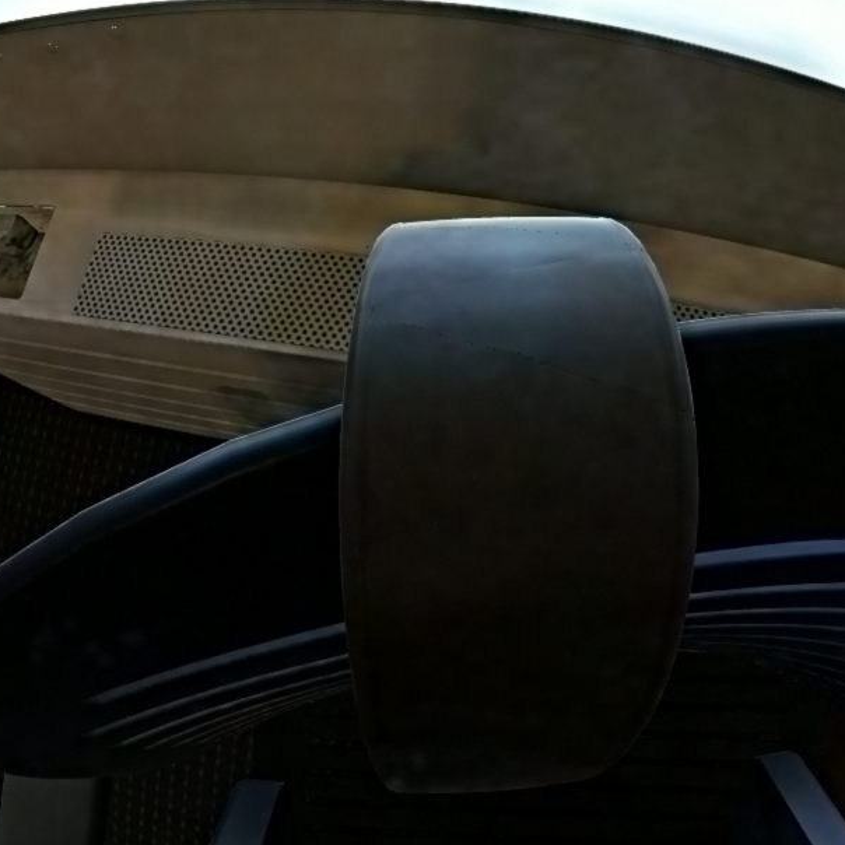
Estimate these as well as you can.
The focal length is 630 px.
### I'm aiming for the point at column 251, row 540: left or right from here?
Left

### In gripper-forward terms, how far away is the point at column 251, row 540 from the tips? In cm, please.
0.7 cm

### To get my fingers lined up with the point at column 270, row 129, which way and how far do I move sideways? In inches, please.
Left by 4.6 in

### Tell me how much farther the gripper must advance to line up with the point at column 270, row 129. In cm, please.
29.5 cm

